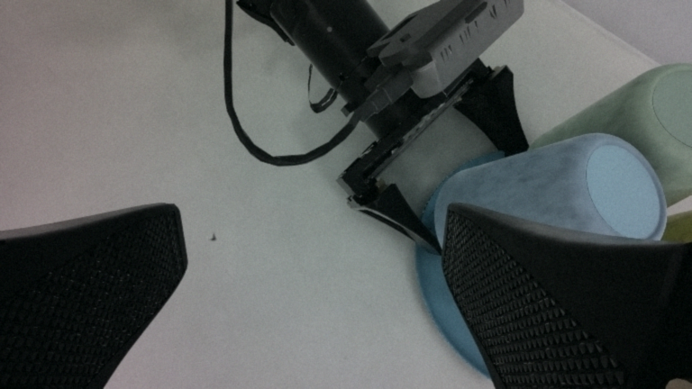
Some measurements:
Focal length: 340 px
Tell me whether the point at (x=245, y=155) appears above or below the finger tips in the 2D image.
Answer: above
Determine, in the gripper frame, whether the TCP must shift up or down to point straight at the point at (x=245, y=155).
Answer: down
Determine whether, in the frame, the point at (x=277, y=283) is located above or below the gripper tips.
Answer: below
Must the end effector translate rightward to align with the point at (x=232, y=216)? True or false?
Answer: false
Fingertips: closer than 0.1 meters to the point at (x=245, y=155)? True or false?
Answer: false
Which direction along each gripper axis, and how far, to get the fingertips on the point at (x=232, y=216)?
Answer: left 0.082 meters; down 0.056 meters; forward 0.166 meters
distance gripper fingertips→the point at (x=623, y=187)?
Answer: 0.131 meters
